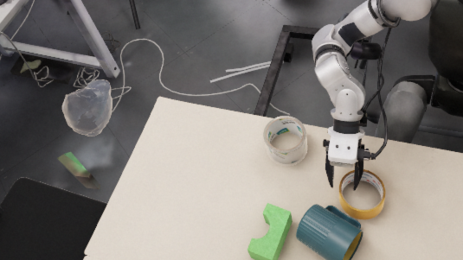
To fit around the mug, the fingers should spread 12.4cm.
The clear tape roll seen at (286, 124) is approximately 9.0cm in width.
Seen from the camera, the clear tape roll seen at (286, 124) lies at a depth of 106.9cm.
